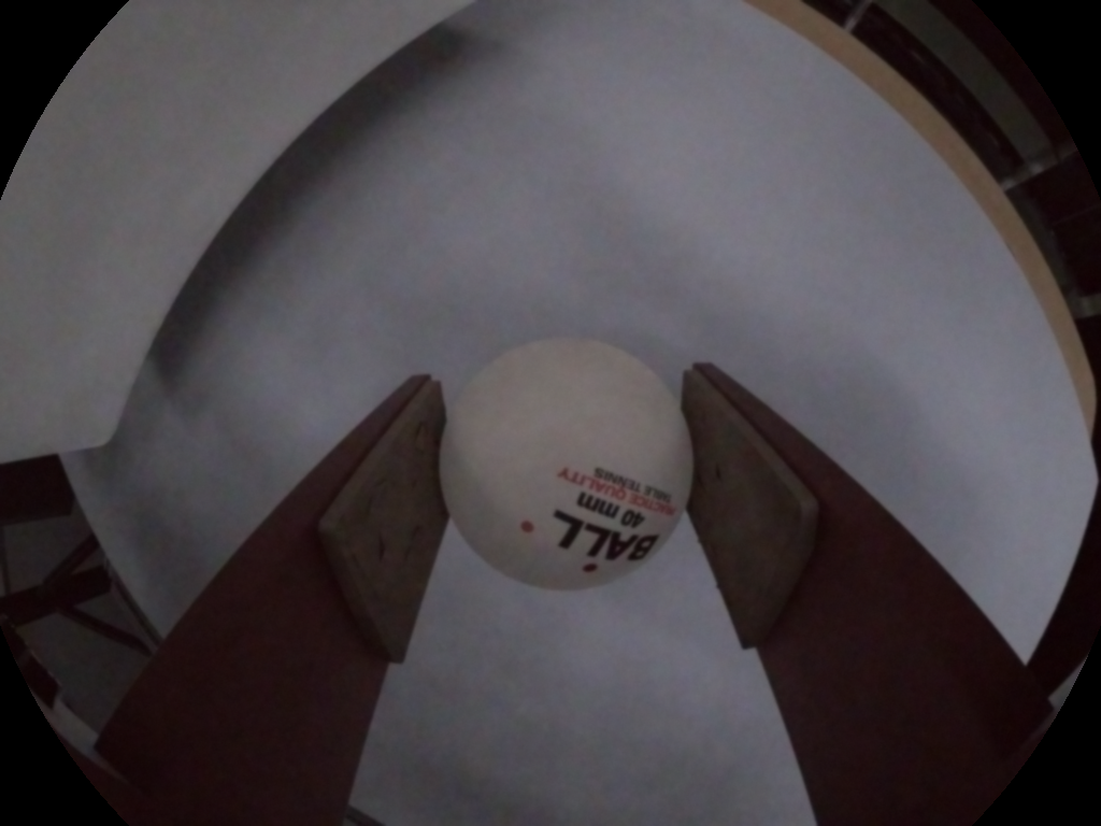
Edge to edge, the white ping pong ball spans 3.4 centimetres.
